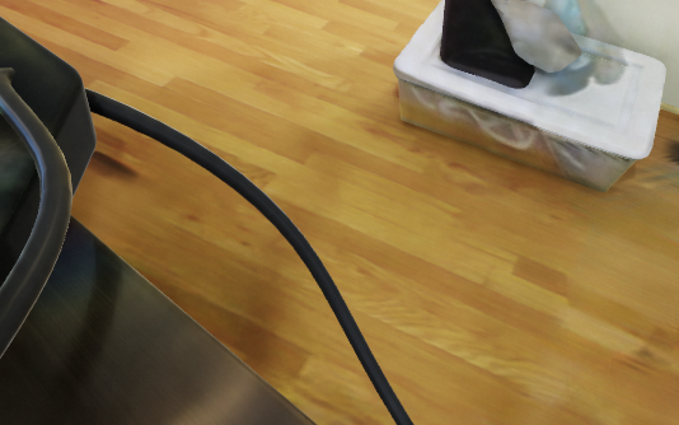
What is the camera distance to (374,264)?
1191 mm

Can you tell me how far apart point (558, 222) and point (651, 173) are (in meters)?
0.31

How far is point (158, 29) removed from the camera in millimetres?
1691

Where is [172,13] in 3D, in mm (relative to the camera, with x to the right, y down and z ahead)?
(-455, -543, 1754)

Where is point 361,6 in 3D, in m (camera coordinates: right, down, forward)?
(0.066, -0.602, 1.863)

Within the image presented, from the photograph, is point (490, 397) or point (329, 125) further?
point (329, 125)

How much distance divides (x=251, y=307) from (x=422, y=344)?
301mm

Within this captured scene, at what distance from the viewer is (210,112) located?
1.47 metres

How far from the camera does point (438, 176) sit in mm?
1375

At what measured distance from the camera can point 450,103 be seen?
138.0 cm

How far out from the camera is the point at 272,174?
1339 millimetres

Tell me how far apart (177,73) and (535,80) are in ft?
2.78

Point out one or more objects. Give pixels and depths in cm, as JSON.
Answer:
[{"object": "storage box", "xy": [527, 146], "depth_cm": 137.5}, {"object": "black cloth", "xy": [485, 34], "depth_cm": 145.8}, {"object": "grey cloth", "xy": [537, 41], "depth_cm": 145.8}]

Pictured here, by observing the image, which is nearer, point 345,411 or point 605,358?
point 345,411

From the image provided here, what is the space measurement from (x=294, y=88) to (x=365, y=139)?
9.67 inches

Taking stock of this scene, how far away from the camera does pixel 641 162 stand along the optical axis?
57.55 inches

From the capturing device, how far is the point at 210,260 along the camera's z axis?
46.04 inches

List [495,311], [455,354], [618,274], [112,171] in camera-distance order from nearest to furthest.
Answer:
1. [455,354]
2. [495,311]
3. [618,274]
4. [112,171]
